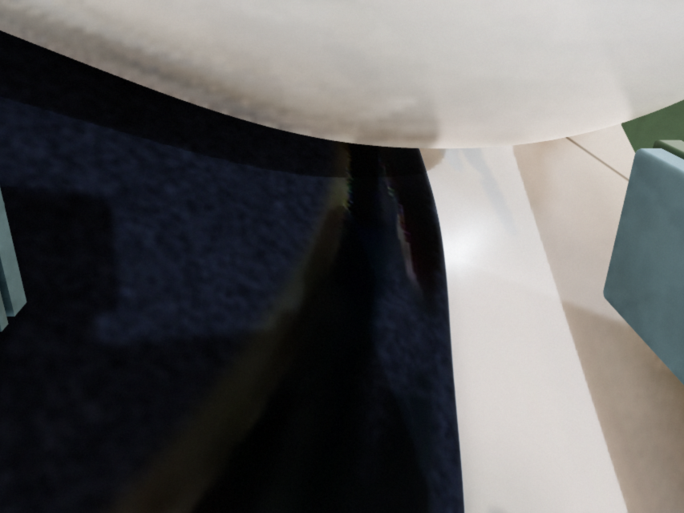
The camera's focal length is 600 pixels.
From the viewpoint of this photo, the point at 523,488 is 7 inches away.
From the viewpoint of this photo, the point at 439,408 is 6 inches away.
From the viewpoint of this photo, the point at 36,119 is 5 inches away.
